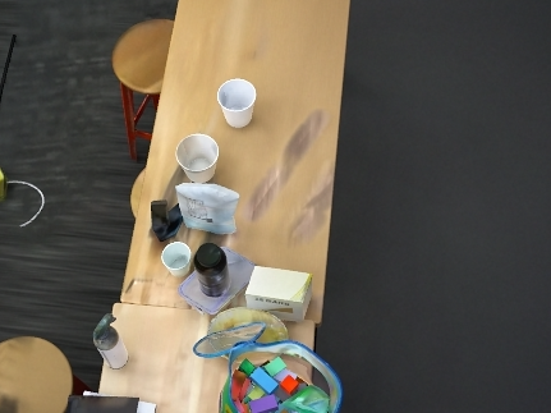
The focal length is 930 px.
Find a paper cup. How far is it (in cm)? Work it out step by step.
Position in the image: (196, 148)
Edge pixels: (176, 158), (217, 158)
Apparent size = 217 - 176 = 41 px
Physical size ~ 13.2 cm
Depth = focal length * physical size / apparent size = 930 * 13.2 / 41 = 299.4 cm
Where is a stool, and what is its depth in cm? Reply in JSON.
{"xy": [134, 49], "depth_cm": 359.9}
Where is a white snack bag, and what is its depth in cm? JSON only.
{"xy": [211, 212], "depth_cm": 272.0}
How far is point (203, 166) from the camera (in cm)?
296.5
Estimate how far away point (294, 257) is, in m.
2.786
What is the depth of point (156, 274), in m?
2.811
